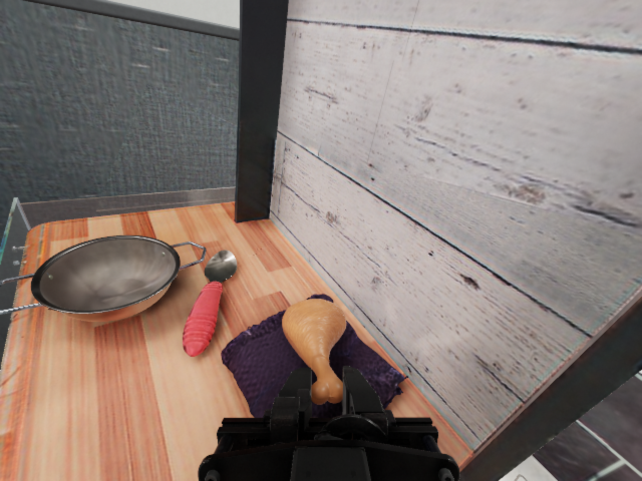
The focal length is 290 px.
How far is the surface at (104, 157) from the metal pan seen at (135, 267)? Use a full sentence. The estimated distance from the metal pan seen at (135, 267) to the surface at (104, 157) is 189 mm.
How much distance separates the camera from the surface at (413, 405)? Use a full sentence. From the lens, the surface at (413, 405) is about 219 mm away.
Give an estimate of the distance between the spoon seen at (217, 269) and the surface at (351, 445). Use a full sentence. As the crow flies, the spoon seen at (217, 269) to the surface at (351, 445) is 230 mm.
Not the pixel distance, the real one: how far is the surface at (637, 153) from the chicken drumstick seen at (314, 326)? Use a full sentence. The direct distance between the surface at (637, 153) and the chicken drumstick seen at (314, 326) works out to 179 mm.
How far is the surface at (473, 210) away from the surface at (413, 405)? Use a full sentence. In the real scene, the surface at (473, 210) and the surface at (413, 405) are separated by 151 mm, point to point.
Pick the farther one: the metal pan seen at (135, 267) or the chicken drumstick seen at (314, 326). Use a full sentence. Comparing how far the metal pan seen at (135, 267) and the chicken drumstick seen at (314, 326) are from the camera, the farther is the metal pan.
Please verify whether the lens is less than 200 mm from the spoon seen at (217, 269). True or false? False
